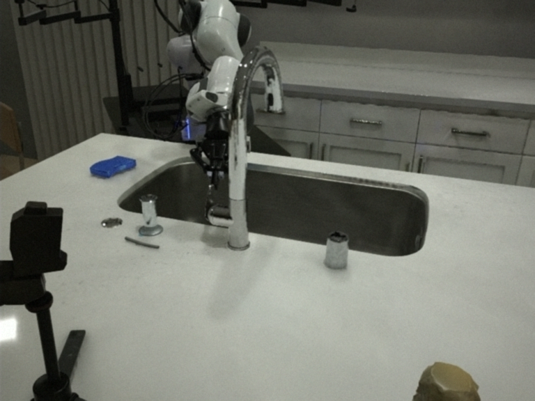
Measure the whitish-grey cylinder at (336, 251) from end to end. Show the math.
Physical size ≈ 7.3 cm
Edge pixels: (335, 269), (338, 231)
Size in the image = √((338 - 335)² + (269 - 231)²) = 38 px
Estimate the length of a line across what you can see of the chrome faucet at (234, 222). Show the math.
Physical size ≈ 7.2 cm
Edge pixels: (214, 224), (248, 222)
Size in the image = √((248 - 214)² + (224 - 222)²) = 34 px
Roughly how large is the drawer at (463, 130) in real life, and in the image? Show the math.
Physical size ≈ 47.4 cm
Edge pixels: (418, 125), (525, 137)
Size in the image = √((525 - 418)² + (137 - 125)²) = 108 px
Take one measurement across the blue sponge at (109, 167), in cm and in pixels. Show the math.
Physical size ≈ 12.5 cm
Edge pixels: (92, 173), (135, 159)
Size in the image = √((135 - 92)² + (173 - 159)²) = 45 px
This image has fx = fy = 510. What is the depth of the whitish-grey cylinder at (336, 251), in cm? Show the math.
Depth = focal length · physical size / size in the image = 510 · 7.3 / 38 = 98.0 cm
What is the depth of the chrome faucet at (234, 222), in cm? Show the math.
Depth = focal length · physical size / size in the image = 510 · 7.2 / 34 = 108.0 cm
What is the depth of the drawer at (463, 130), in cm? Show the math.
Depth = focal length · physical size / size in the image = 510 · 47.4 / 108 = 223.8 cm
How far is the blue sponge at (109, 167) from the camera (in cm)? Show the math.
Depth = focal length · physical size / size in the image = 510 · 12.5 / 45 = 141.7 cm
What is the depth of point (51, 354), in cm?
59.7
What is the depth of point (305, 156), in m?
2.705
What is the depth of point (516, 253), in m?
1.068
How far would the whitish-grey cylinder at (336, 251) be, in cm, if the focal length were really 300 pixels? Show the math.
Depth = focal length · physical size / size in the image = 300 · 7.3 / 38 = 57.6 cm
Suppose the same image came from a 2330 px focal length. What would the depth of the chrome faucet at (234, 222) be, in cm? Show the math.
Depth = focal length · physical size / size in the image = 2330 · 7.2 / 34 = 493.4 cm
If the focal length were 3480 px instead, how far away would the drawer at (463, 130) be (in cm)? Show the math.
Depth = focal length · physical size / size in the image = 3480 · 47.4 / 108 = 1527.3 cm
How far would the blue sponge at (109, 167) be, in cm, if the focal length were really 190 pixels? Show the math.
Depth = focal length · physical size / size in the image = 190 · 12.5 / 45 = 52.8 cm
